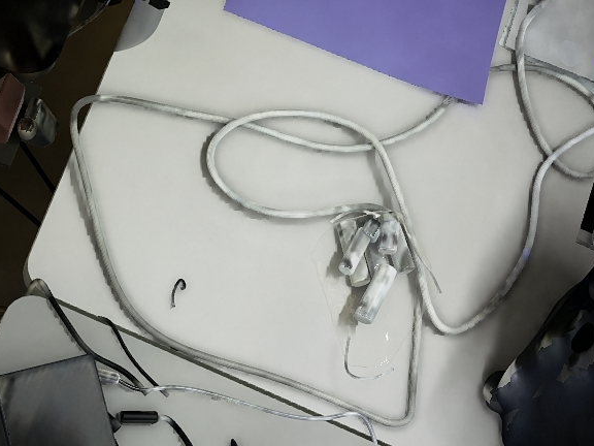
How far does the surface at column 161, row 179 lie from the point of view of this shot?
~2.86 m
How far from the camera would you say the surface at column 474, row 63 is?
~3.04 m
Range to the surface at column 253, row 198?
~2.89 m
